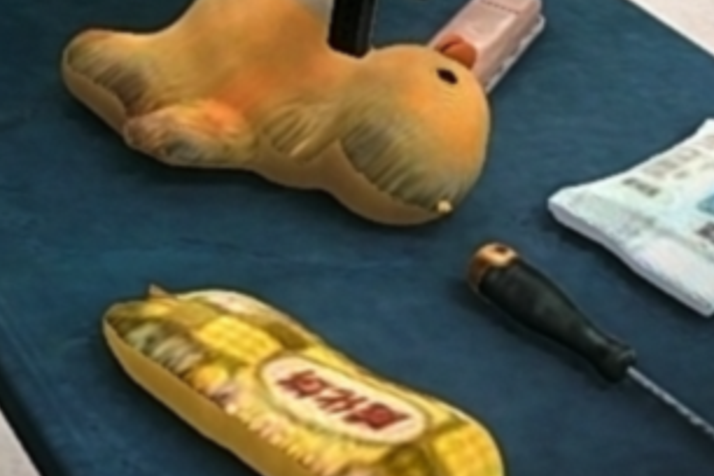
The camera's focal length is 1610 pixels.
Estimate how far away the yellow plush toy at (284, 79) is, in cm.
92.1
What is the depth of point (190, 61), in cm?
87.7
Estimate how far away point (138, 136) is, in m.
0.859
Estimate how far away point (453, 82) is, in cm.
85.1
